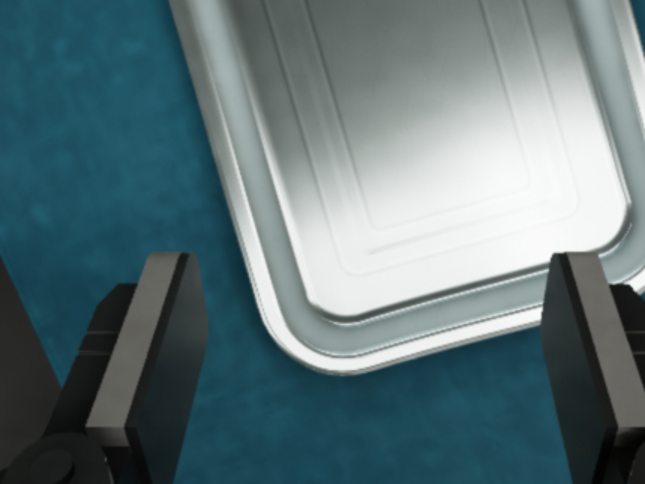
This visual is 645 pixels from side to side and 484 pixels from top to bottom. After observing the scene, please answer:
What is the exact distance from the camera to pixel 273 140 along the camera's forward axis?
36.8 centimetres

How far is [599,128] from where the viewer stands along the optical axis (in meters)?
0.35

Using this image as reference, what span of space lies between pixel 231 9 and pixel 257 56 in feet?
0.08

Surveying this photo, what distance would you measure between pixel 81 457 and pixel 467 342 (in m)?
0.26

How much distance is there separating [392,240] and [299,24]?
10.7 cm

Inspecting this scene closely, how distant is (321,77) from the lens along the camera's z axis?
361 millimetres

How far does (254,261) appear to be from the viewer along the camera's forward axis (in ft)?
1.18

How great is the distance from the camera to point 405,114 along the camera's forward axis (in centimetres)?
35.8

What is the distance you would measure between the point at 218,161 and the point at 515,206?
0.439 feet

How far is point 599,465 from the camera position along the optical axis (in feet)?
0.36

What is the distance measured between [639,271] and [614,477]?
0.821ft

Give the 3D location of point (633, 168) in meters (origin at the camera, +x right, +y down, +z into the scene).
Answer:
(0.136, -0.032, 0.339)

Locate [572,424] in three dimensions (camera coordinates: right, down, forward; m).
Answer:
(0.038, 0.028, 0.121)

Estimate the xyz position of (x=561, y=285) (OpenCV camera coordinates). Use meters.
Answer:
(0.038, 0.007, 0.126)

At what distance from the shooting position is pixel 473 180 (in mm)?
357

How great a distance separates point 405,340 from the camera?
1.161ft

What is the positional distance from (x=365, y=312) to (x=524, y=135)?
10.8cm

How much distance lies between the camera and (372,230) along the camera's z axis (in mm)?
366
